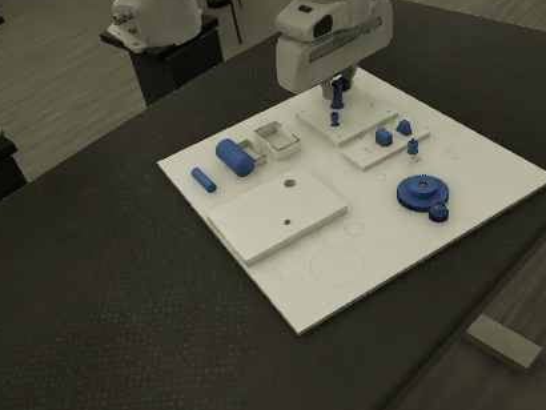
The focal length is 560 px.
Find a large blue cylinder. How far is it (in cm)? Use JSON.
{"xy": [243, 167], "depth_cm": 78.4}
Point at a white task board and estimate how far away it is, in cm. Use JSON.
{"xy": [334, 233], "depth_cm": 68.7}
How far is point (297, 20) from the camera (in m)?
0.718
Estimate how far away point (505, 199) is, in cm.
67.7
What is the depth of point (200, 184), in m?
0.795
